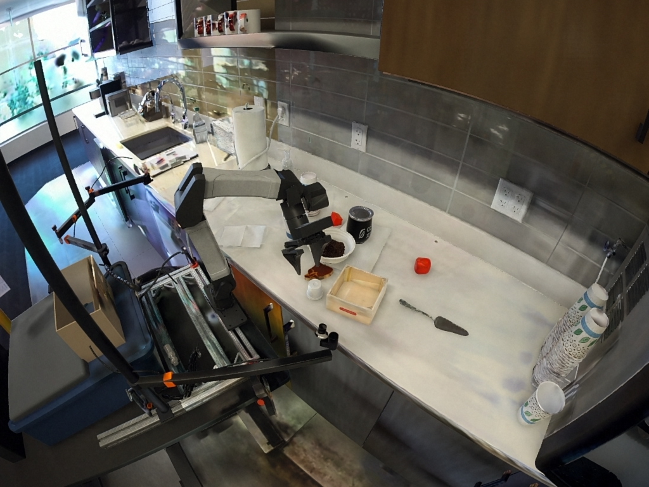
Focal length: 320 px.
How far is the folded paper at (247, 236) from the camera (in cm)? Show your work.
True size ≈ 16.4 cm
Edge pixels: (221, 236), (266, 236)
Size in the image = 266 - 221 = 45 px
Distance from the camera = focal length · true size / size in the image = 320 · 16.4 / 45 = 116.6 cm
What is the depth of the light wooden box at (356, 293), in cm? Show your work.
True size ≈ 14.0 cm
Edge pixels: (333, 284), (380, 302)
Size in the image = √((380 - 333)² + (302 - 284)²) = 50 px
Distance from the camera = focal length · true size / size in the image = 320 · 14.0 / 50 = 89.6 cm
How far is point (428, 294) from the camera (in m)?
0.94
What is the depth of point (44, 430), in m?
0.50
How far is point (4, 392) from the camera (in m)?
0.55
